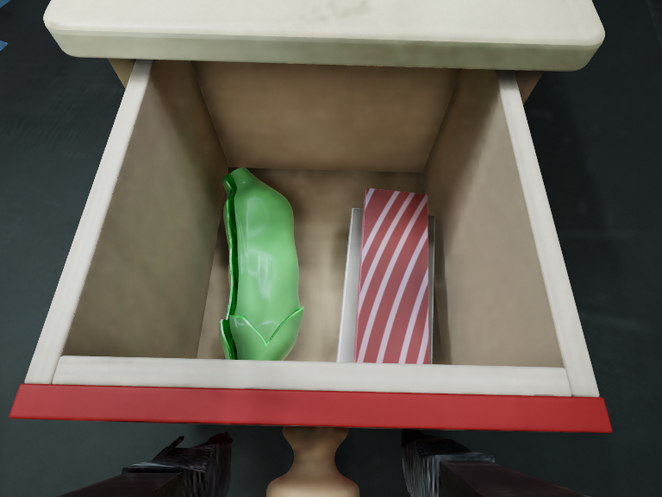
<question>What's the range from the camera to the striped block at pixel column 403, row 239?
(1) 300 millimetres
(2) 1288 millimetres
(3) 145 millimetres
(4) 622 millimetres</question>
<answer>3</answer>
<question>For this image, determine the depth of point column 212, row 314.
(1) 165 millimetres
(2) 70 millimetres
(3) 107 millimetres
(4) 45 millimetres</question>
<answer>1</answer>
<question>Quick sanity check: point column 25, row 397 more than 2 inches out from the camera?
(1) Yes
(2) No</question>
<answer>1</answer>
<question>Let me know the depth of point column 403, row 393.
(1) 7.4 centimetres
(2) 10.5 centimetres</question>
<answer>1</answer>
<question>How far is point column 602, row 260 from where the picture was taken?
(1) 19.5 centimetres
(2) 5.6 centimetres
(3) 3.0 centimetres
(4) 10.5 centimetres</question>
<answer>1</answer>
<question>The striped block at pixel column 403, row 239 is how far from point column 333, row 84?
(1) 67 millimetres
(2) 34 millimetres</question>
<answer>1</answer>
